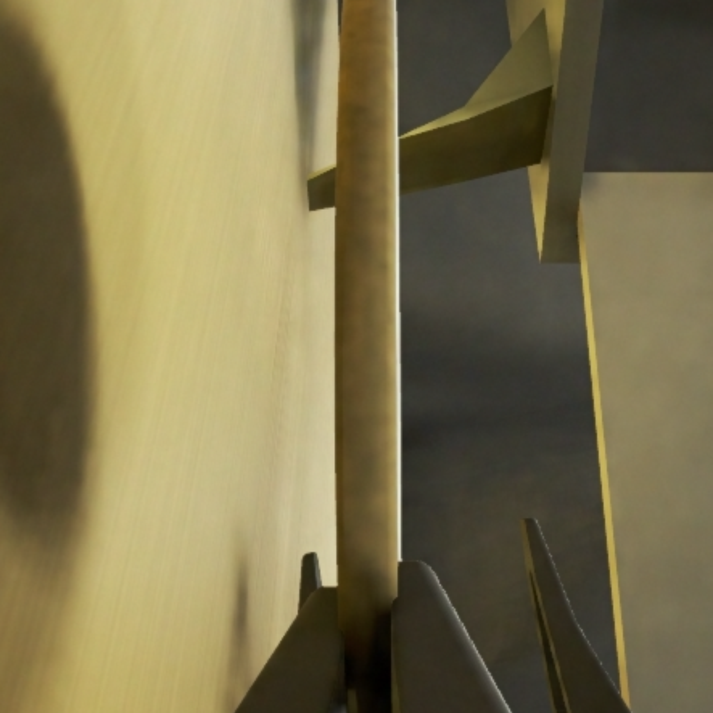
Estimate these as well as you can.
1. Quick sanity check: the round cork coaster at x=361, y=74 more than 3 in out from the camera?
yes
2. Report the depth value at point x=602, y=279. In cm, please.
54.5 cm
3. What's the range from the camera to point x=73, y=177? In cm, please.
17.8 cm
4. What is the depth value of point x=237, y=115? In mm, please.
355 mm
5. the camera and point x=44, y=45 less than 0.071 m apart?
no
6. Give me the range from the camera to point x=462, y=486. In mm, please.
1325 mm
